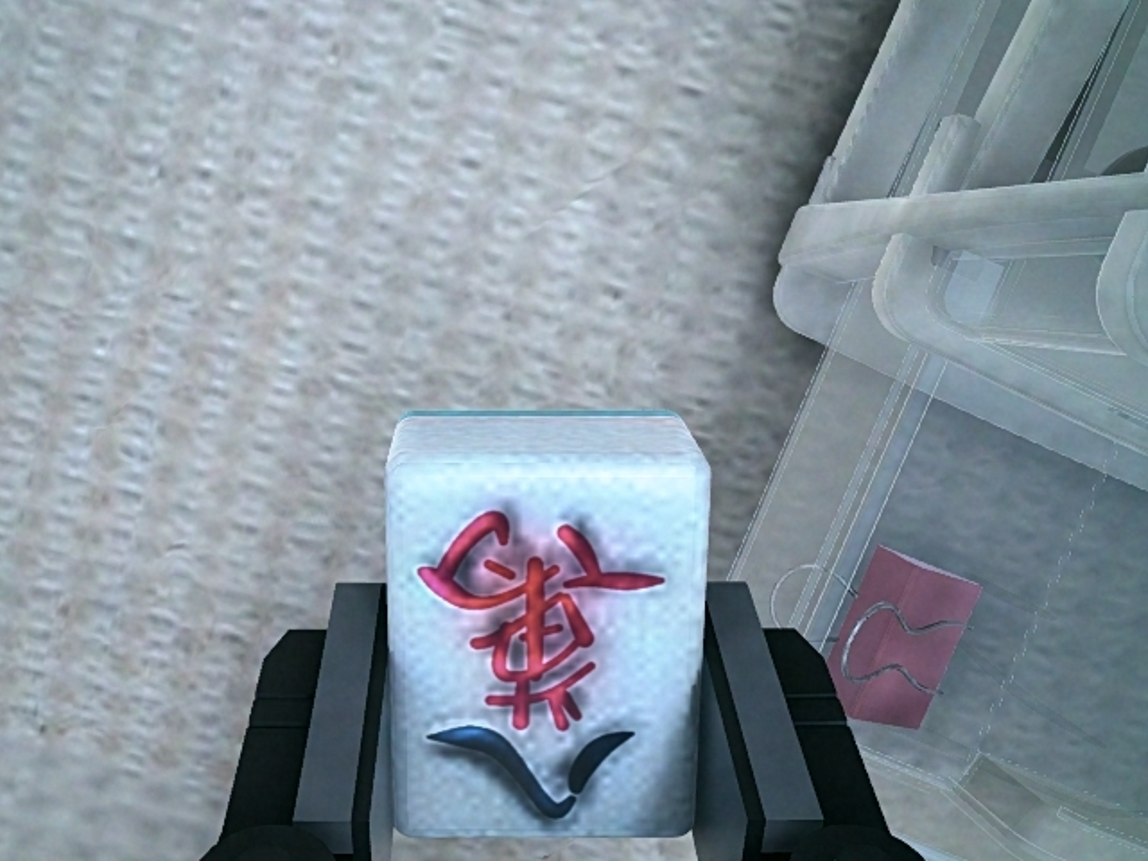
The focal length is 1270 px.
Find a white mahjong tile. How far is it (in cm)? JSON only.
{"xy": [558, 565], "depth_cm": 12.6}
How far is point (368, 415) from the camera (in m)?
0.247
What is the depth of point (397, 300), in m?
0.245
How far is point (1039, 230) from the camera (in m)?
0.145
